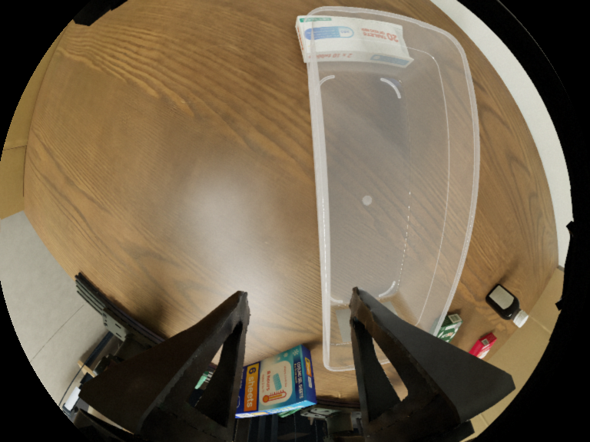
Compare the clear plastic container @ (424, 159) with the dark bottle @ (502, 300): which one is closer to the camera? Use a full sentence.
Checking the clear plastic container @ (424, 159) against the dark bottle @ (502, 300), the one with less depth is the clear plastic container.

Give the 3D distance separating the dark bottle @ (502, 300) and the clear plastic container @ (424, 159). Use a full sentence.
The estimated distance from the clear plastic container @ (424, 159) to the dark bottle @ (502, 300) is 14in.

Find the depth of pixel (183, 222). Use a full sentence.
From where the picture was taken, pixel (183, 222) is about 9in away.

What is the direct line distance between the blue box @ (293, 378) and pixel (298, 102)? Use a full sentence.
As the crow flies, the blue box @ (293, 378) to pixel (298, 102) is 14in.

